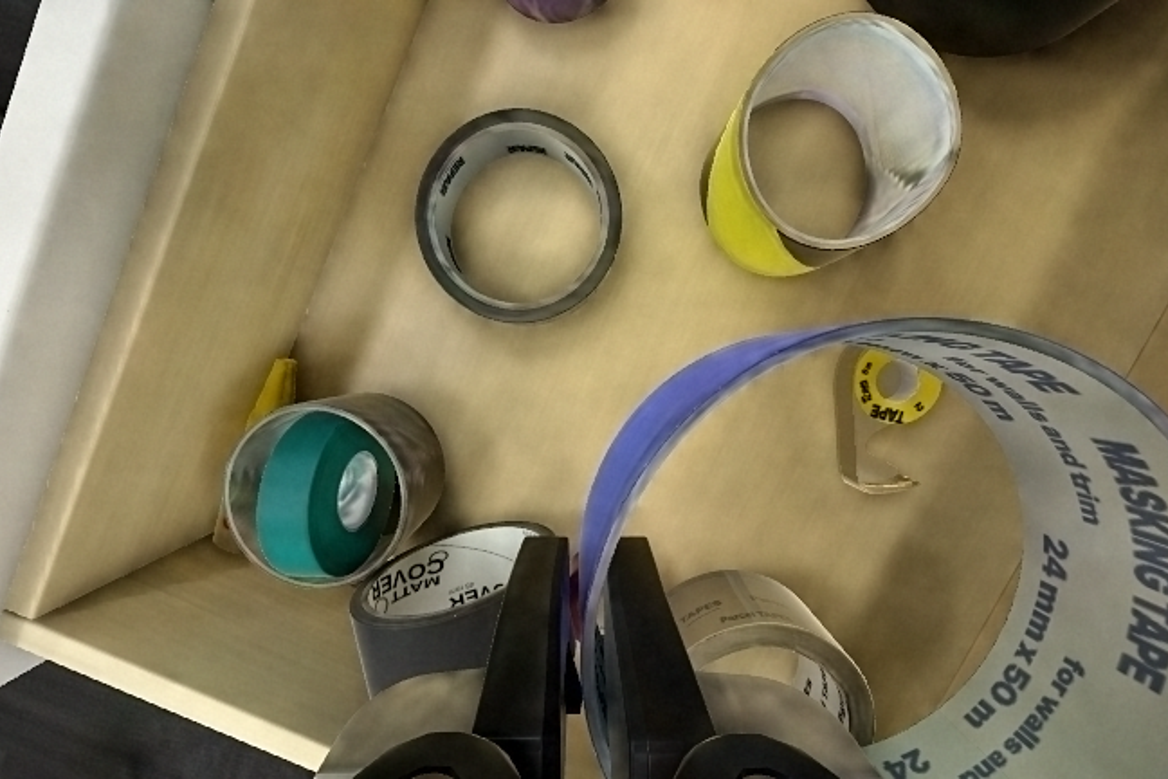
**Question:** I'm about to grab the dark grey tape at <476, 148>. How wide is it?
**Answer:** about 0.094 metres

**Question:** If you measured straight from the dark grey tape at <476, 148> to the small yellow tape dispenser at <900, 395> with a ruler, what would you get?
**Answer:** about 0.241 metres

